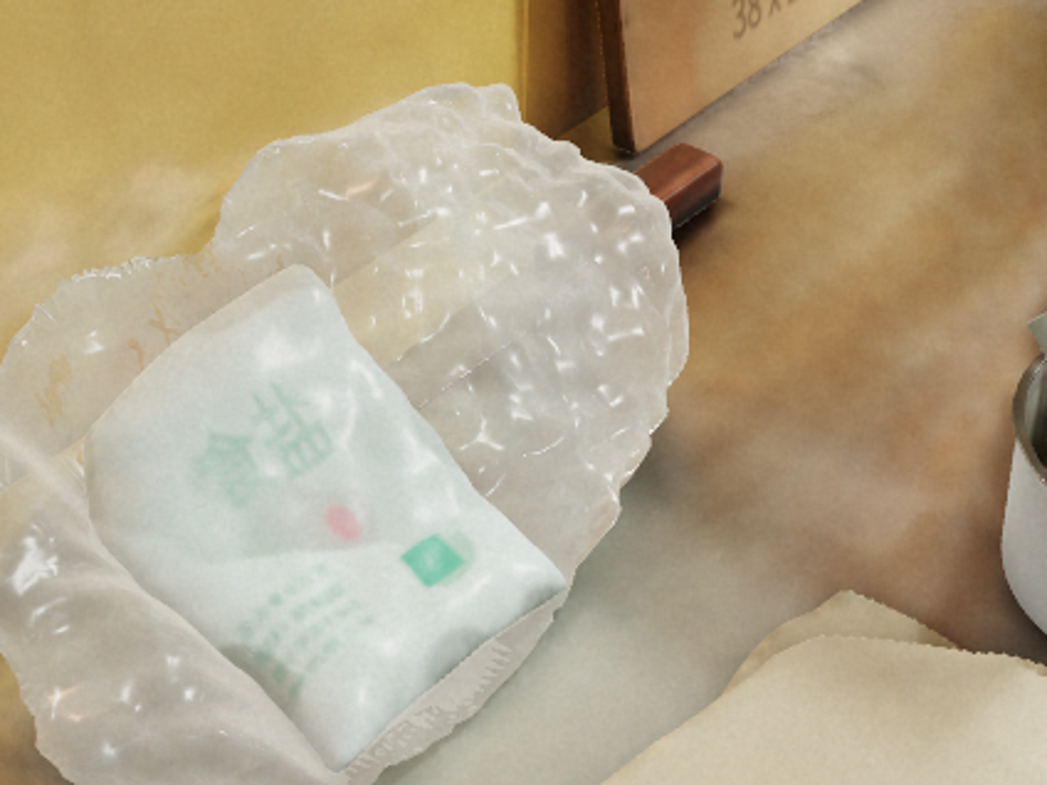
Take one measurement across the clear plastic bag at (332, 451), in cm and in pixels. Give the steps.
Real size ~ 21.0 cm
Opposite edges: (197, 254), (496, 688)
Apparent size = sqrt((496 - 197)**2 + (688 - 254)**2) = 527 px
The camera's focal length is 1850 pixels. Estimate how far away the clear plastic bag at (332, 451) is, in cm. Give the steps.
Depth = focal length * real size / apparent size = 1850 * 21.0 / 527 = 73.7 cm
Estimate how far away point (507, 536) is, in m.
0.704
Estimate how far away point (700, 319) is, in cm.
83.9
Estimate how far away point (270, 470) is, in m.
0.696
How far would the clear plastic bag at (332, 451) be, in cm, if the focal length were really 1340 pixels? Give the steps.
Depth = focal length * real size / apparent size = 1340 * 21.0 / 527 = 53.4 cm
